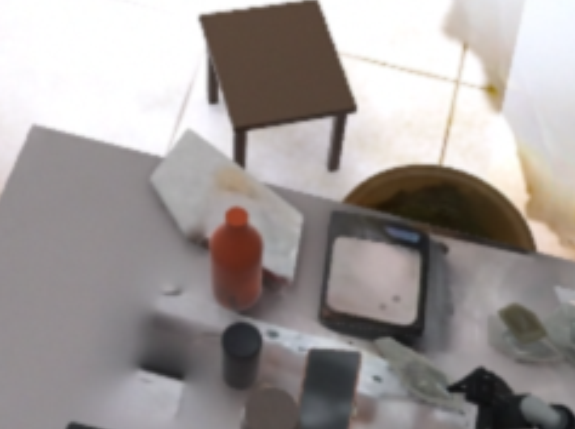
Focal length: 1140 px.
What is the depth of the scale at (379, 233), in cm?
191.8
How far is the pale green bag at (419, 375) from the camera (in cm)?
187.3
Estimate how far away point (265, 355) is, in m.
1.85
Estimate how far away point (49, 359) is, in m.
1.79
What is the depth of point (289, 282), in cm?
189.9
